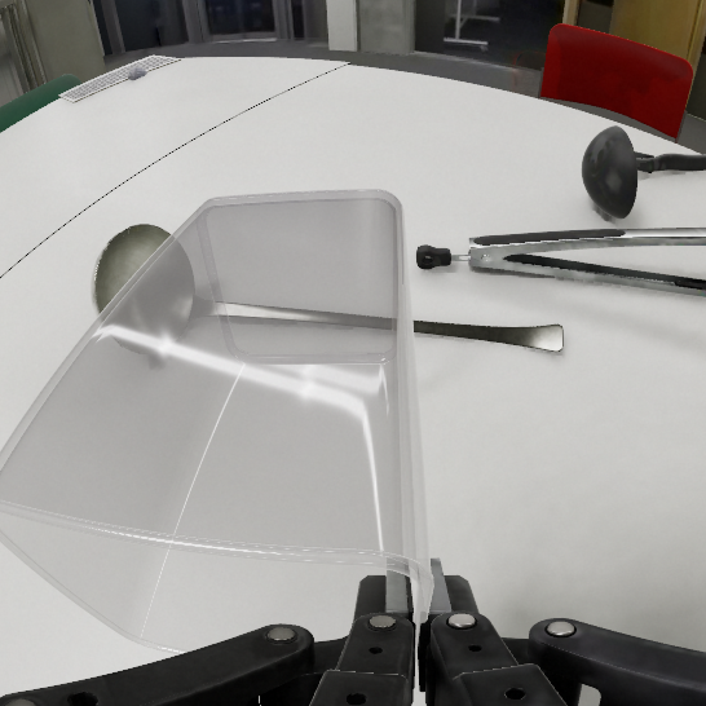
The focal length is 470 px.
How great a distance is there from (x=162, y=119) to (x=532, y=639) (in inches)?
31.76

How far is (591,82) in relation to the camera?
1.161 meters

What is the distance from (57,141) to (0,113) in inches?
24.22

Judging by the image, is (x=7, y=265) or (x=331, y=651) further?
(x=7, y=265)

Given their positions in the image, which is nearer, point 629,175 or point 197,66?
point 629,175

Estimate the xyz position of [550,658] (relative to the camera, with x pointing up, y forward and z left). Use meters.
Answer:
(-0.054, 0.064, -0.033)

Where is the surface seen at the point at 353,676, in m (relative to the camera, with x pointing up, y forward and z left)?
(-0.045, 0.054, 0.001)

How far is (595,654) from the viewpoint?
58mm

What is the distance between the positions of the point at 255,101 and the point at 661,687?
788 mm

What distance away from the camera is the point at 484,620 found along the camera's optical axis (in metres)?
0.077

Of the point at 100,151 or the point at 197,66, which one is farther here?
the point at 197,66

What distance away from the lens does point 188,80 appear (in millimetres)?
808

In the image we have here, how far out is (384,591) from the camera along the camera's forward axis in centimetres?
10.7

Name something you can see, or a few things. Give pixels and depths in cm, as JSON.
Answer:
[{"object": "black ladle", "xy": [610, 177], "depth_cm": 35.2}, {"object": "clear container", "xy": [132, 502], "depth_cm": 7.4}, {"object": "red chair", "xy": [601, 65], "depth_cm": 110.1}]

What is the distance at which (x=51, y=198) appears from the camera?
51.6cm

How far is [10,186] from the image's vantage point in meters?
0.575

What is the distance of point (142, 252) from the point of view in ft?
1.038

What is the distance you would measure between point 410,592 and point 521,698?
0.052 meters
